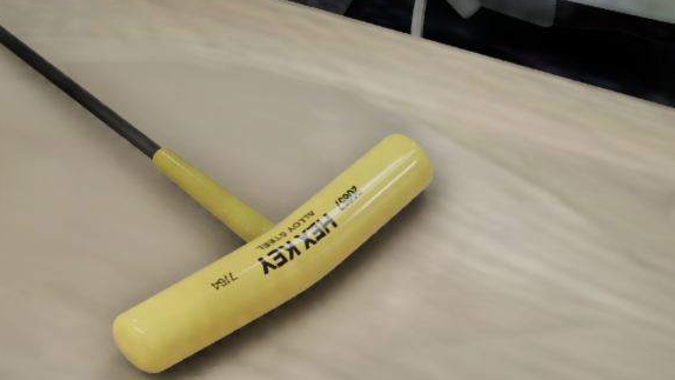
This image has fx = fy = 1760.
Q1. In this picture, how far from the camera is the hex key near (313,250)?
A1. 0.357 m.

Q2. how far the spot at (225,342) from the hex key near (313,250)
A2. 0.026 m.

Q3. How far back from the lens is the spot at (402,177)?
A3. 0.372 m.

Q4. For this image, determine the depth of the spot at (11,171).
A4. 0.389 m.

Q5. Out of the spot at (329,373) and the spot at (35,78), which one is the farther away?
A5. The spot at (35,78).

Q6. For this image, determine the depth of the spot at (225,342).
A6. 0.355 m.

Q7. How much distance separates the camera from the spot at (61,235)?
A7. 0.375 m.

